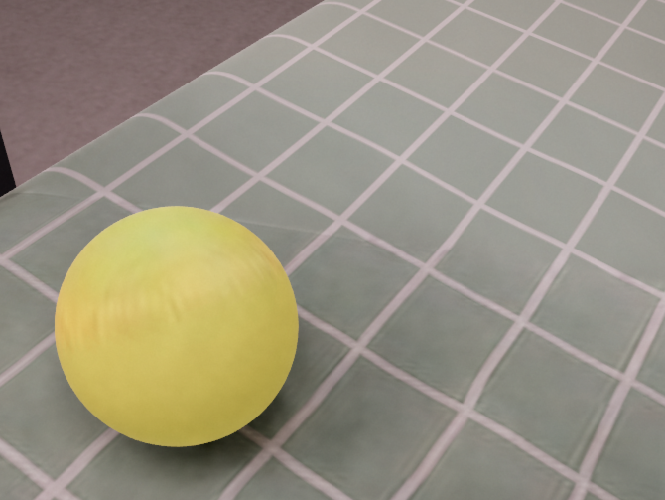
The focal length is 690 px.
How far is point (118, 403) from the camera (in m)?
0.160
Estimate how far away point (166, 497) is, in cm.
18.8
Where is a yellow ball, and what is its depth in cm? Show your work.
Position in the image: (155, 313)
Endpoints: (90, 240), (261, 412)
Span in the image = sqrt((261 - 90)**2 + (412 - 240)**2) = 243 px
Actual span ~ 5.9 cm
Depth = focal length * actual span / span in the image = 690 * 5.9 / 243 = 16.8 cm
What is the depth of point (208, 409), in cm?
16.1
